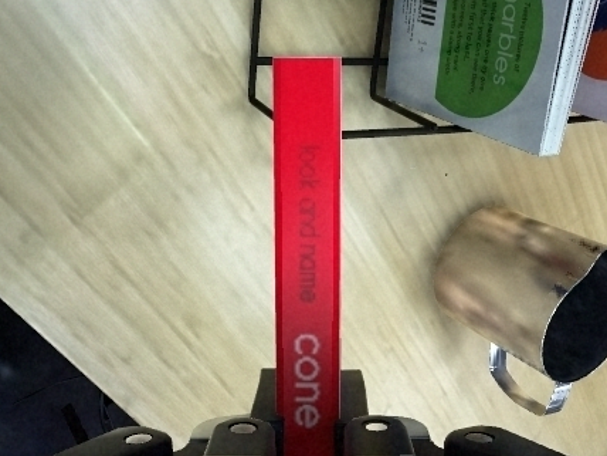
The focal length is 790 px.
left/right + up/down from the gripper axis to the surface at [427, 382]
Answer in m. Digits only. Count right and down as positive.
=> +0.074, +0.091
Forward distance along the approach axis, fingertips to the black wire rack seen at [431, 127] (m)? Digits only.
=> 0.165
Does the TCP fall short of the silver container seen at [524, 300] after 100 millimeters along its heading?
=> yes
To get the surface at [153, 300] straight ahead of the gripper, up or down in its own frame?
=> down
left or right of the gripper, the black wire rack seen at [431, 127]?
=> right
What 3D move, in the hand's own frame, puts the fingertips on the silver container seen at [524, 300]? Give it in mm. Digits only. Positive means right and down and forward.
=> +110, +20, +212
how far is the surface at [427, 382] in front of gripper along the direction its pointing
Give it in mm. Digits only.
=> 293
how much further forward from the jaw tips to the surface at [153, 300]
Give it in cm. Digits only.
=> 17.7
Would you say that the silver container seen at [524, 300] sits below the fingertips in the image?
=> no
